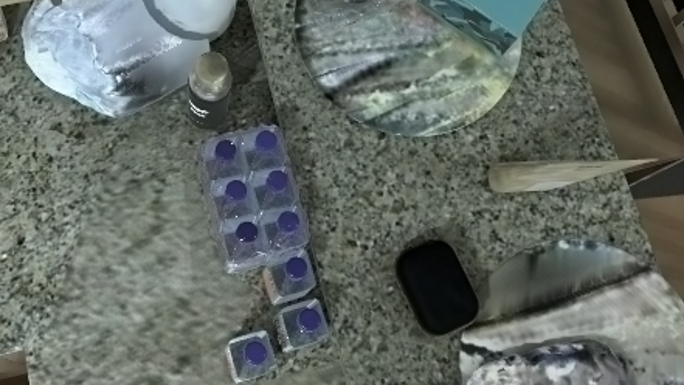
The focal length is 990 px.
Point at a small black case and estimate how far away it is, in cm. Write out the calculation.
Location: (455, 298)
Edges: (413, 245), (456, 331)
Span in pixels = √((456 - 413)² + (331 - 245)²) = 96 px
Physical span ≈ 13.5 cm
Distance = focal length · physical span / span in pixels = 990 · 13.5 / 96 = 139.2 cm
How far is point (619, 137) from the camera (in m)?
1.953
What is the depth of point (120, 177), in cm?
162.6
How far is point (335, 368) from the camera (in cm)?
154.8
